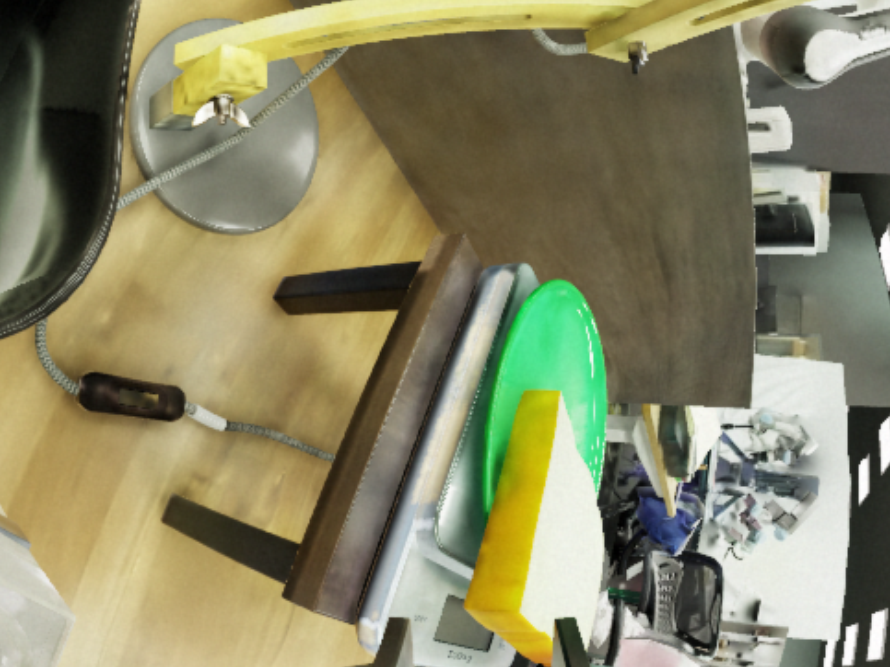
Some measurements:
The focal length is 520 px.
What left-right and up-down translation of the end effector aligns it with the desk lamp at (218, 56), leaving depth alone (mm)?
Answer:
Left: 120 millimeters, then up: 229 millimeters
What left-right and up-down translation of the end effector aligns it with the small dark brown stand at (380, 432), leaving depth alone (mm)?
Answer:
Left: 42 millimeters, then up: 61 millimeters
What left-right and up-down translation of the end effector aligns it with the bread slice at (544, 522), leaving depth alone (mm)?
Answer:
Right: 24 millimeters, then up: 25 millimeters
What left-right and up-down translation of the end effector aligns it with the surface at (476, 435), leaving depth alone (mm)?
Answer:
Left: 3 millimeters, then up: 57 millimeters
What left-right and up-down translation of the end effector aligns it with the inline cable switch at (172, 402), leaving depth alone (mm)?
Answer:
Left: 168 millimeters, then up: 67 millimeters
What left-right and up-down translation of the end effector aligns it with the surface at (592, 356), leaving depth alone (mm)?
Answer:
Right: 70 millimeters, then up: 89 millimeters
What is the lateral distance, with direction, from the gripper tips to the surface at (417, 50) (mm)?
Answer:
Left: 49 millimeters
